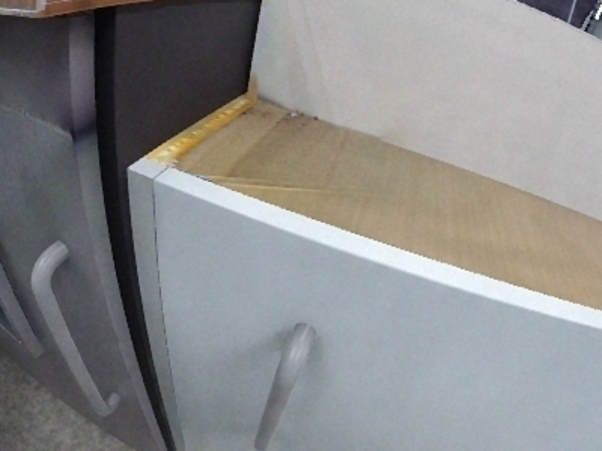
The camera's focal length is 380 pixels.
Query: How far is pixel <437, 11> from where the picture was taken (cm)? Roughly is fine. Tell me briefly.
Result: Roughly 16 cm.
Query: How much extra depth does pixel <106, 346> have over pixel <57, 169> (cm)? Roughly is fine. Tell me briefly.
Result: Close to 8 cm.
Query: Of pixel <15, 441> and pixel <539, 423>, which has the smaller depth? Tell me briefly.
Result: Looks like pixel <539, 423>.
